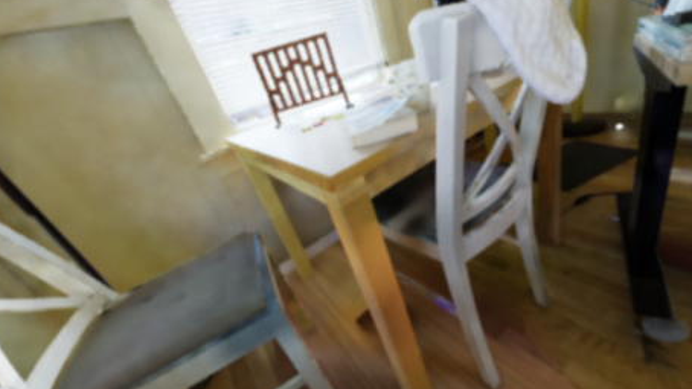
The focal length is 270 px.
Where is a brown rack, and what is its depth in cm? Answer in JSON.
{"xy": [302, 41], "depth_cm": 91.6}
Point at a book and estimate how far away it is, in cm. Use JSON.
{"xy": [371, 130], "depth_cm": 48.0}
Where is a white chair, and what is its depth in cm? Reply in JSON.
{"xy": [147, 347], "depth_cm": 52.1}
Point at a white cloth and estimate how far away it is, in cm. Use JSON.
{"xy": [558, 73], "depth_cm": 41.8}
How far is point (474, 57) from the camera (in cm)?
40.7
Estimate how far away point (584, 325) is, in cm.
82.6
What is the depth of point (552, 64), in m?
0.412
